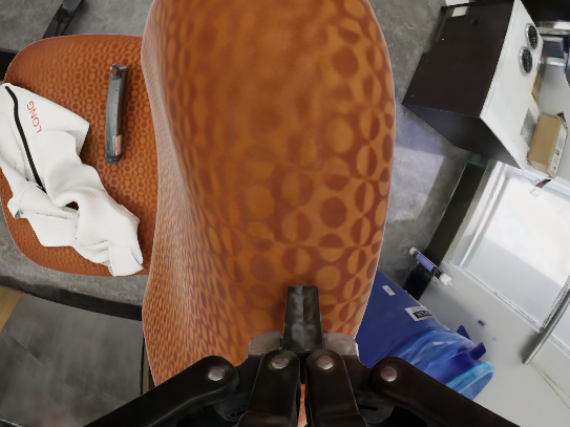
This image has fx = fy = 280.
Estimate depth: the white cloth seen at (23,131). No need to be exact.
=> 37 centimetres
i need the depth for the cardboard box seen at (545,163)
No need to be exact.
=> 85 centimetres
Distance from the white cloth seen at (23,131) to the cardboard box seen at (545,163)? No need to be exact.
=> 174 centimetres
